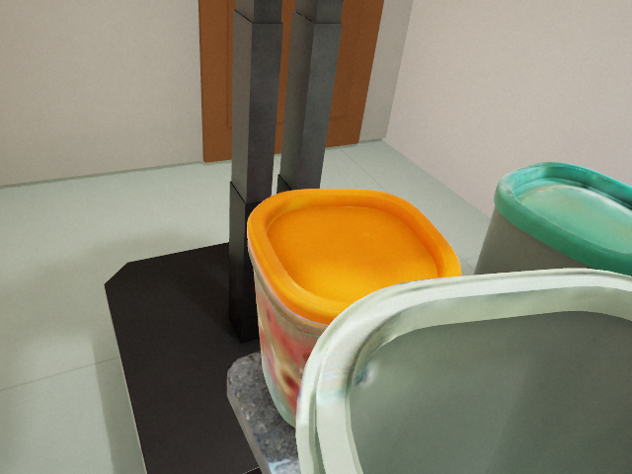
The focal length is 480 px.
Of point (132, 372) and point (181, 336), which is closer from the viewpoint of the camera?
point (132, 372)

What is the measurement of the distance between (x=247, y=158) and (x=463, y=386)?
57.5 centimetres

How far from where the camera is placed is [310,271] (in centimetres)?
27.1

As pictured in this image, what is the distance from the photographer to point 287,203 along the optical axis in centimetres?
31.2

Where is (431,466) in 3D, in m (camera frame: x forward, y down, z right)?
(0.276, 0.133, 0.067)

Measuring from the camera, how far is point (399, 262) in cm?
28.7

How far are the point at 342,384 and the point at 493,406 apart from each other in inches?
5.64

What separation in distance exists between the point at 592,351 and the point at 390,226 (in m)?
0.134

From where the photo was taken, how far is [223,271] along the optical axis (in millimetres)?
1180

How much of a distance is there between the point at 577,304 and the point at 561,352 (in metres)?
0.037

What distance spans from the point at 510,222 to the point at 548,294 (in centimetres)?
14.7

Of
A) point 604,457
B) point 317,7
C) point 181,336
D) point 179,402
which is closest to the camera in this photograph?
point 604,457

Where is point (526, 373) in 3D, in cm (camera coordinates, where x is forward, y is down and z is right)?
(25.4, 7.3, 11.3)

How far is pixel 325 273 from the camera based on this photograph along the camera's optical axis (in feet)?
0.889

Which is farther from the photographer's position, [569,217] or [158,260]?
[158,260]

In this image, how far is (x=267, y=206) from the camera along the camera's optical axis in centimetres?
30.3

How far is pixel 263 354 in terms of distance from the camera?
1.089ft

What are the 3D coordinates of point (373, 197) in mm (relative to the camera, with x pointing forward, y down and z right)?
(330, -28, 40)

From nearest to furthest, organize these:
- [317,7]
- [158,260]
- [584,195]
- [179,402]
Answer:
[584,195]
[317,7]
[179,402]
[158,260]

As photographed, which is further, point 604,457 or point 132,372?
point 132,372

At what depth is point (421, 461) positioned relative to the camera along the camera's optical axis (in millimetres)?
271

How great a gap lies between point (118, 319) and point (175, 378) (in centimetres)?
20.7

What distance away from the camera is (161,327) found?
1014 mm
